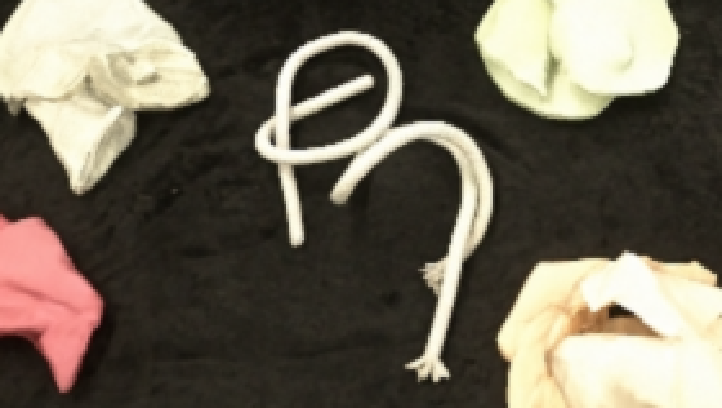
Of the white cloth seen at (73,50) and the pale yellow cloth seen at (591,24), the more remote from the camera is the white cloth.
Of the white rope seen at (393,102) and the peach cloth seen at (694,362), the more remote from the camera is the white rope.
Of the surface at (388,398) and the surface at (96,42), the more remote from the camera is the surface at (96,42).
The distance between the lens and the surface at (653,112) is eighty-three centimetres.
